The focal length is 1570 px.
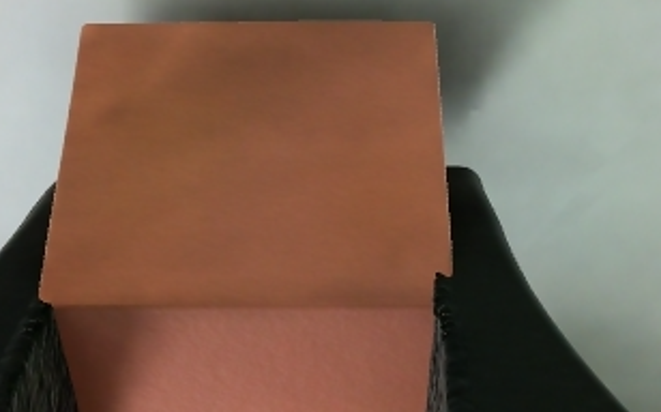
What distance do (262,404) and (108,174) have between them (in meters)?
0.024

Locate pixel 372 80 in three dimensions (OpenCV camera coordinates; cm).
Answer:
(0.4, -1.2, 14.5)

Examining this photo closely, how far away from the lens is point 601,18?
0.163 m

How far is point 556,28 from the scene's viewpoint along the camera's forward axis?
0.537 feet

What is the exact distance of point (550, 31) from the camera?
0.164 metres

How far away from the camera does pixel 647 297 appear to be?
0.197 meters

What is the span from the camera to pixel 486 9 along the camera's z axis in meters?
0.162

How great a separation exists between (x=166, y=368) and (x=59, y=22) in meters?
0.048

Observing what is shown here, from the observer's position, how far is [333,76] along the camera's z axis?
146 millimetres

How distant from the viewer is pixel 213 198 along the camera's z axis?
13.6 centimetres

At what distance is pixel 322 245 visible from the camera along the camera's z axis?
132mm

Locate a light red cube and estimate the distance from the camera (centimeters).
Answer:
(250,271), 13.0 centimeters

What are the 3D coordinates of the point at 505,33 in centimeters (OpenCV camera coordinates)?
(1.8, -1.8, 16.4)
